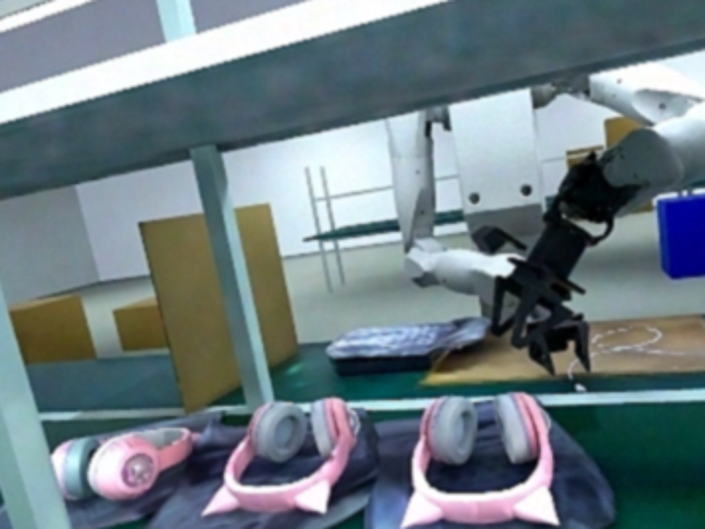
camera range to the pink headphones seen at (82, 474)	0.799 metres.
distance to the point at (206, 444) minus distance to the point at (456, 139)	-0.343 metres.
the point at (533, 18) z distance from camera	0.485 metres.
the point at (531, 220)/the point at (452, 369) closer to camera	The point at (452, 369).
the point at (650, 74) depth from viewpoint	1.026 metres.
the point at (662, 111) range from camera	1.011 metres.
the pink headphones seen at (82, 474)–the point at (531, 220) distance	1.014 metres.
